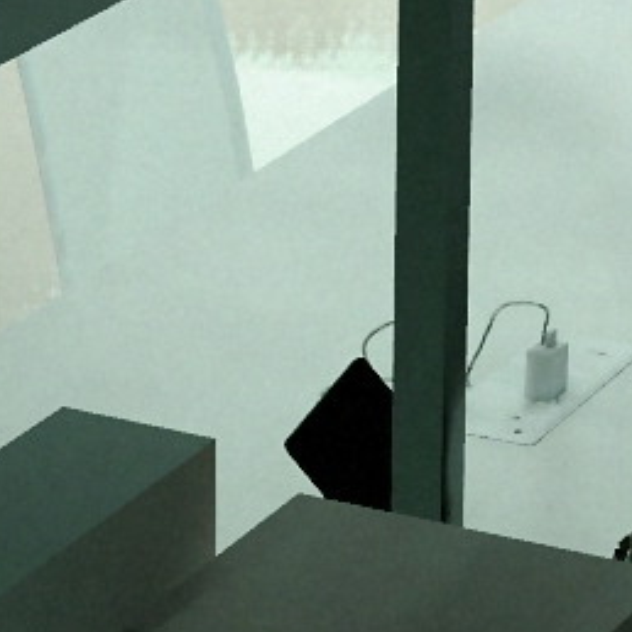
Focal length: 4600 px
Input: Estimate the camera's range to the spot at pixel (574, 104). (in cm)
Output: About 543 cm
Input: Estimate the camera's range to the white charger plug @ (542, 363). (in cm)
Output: About 451 cm
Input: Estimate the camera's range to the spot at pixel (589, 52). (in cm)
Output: About 562 cm
